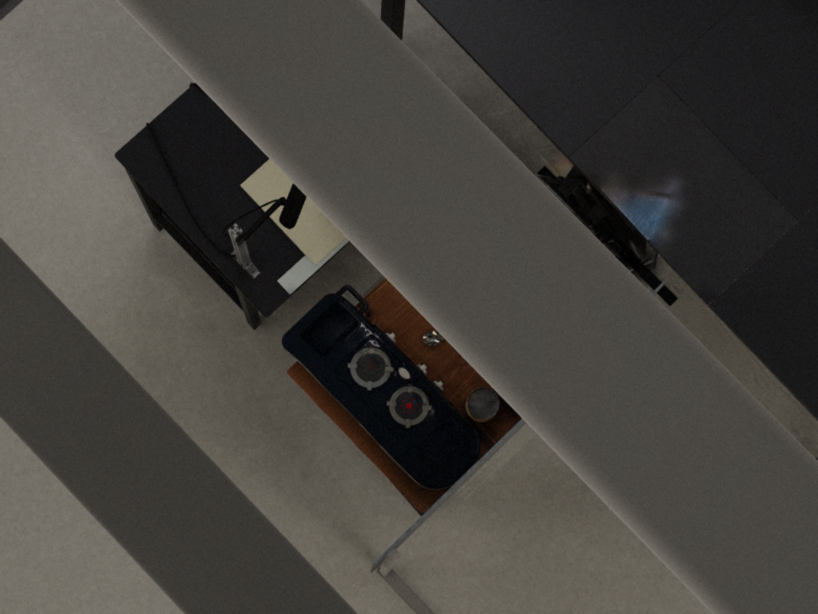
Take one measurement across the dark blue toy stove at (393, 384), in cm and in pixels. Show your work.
True size ≈ 16.5 cm
Opposite edges: (357, 421), (414, 364)
Size in pixels = sqrt((414 - 357)^2 + (421 - 364)^2) = 81 px
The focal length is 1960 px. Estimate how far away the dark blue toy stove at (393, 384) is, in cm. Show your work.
Depth = focal length * true size / size in pixels = 1960 * 16.5 / 81 = 399.3 cm
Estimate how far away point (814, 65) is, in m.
4.110
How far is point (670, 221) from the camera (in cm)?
404.8
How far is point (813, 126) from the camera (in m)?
4.089
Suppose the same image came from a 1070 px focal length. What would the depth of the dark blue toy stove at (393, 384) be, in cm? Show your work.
Depth = focal length * true size / size in pixels = 1070 * 16.5 / 81 = 218.0 cm
